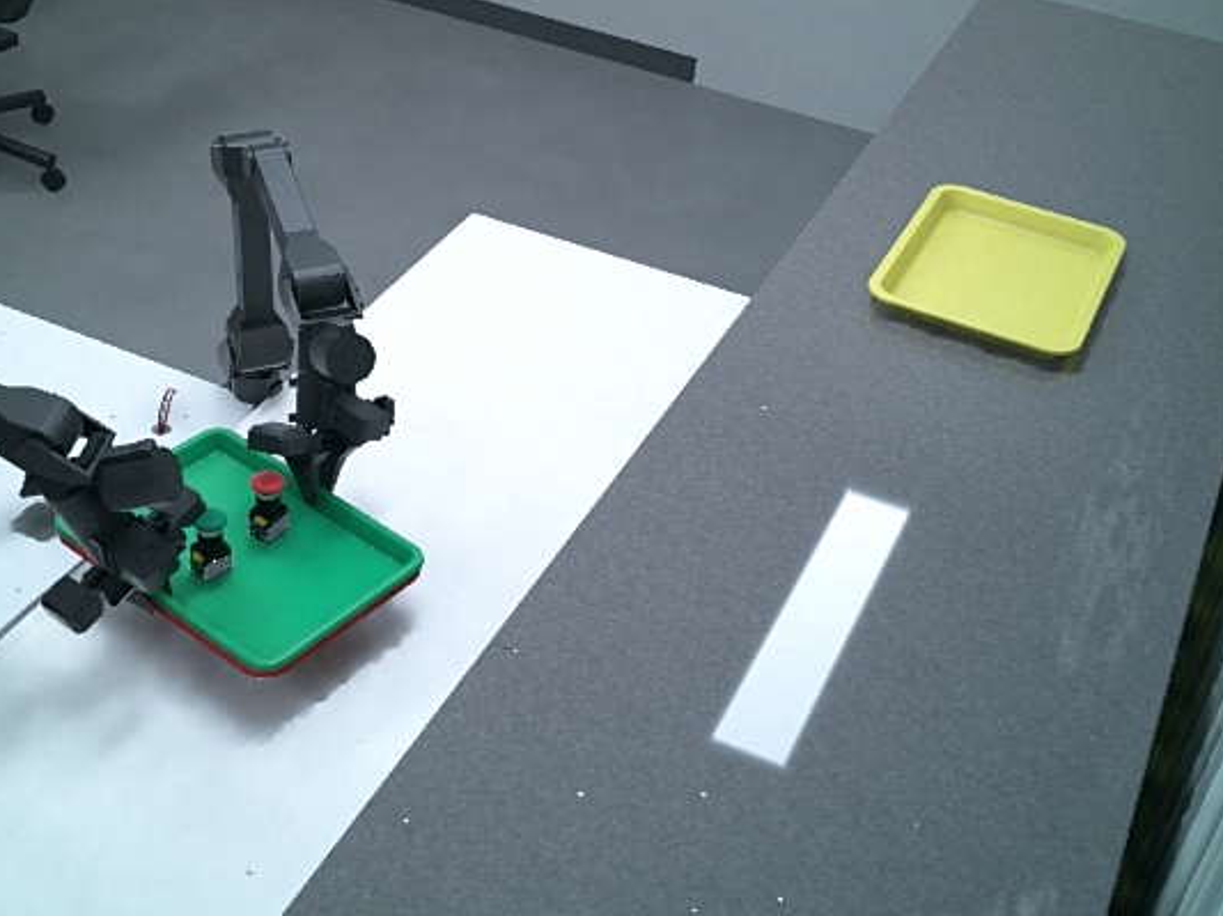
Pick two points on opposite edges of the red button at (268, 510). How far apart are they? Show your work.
Real size ≈ 8.3 cm
Edge pixels: (268, 470), (268, 543)
Size in pixels = 543 - 470 = 73 px
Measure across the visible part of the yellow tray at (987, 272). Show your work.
Real size ≈ 29.8 cm
Edge pixels: (899, 238), (1101, 301)
Size in pixels = sqrt((1101 - 899)^2 + (301 - 238)^2) = 212 px
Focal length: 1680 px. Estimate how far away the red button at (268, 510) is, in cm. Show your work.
Distance = focal length * real size / size in pixels = 1680 * 8.3 / 73 = 191.0 cm
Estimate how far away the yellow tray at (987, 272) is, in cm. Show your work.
Distance = focal length * real size / size in pixels = 1680 * 29.8 / 212 = 236.2 cm
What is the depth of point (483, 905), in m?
1.47
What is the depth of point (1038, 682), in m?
1.76
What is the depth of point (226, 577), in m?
1.82
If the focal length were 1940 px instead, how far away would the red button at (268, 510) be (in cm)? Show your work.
Distance = focal length * real size / size in pixels = 1940 * 8.3 / 73 = 220.6 cm
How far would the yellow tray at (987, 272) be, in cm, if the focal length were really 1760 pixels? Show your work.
Distance = focal length * real size / size in pixels = 1760 * 29.8 / 212 = 247.4 cm
